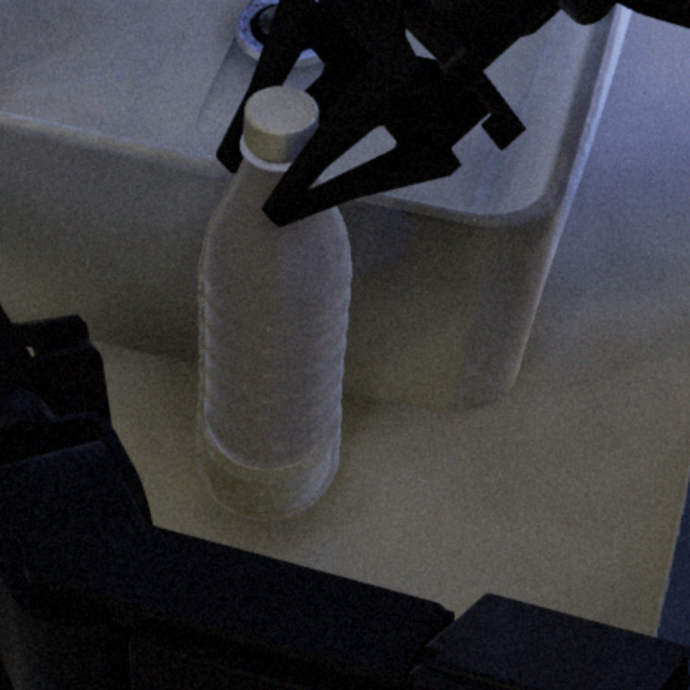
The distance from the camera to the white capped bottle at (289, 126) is 3.4 ft.
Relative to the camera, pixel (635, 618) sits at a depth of 3.9 ft.
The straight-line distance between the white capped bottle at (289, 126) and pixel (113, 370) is 0.9 ft.
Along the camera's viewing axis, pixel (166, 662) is 2.9 ft out.
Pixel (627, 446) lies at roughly 4.1 ft from the camera.
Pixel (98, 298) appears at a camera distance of 4.2 ft.
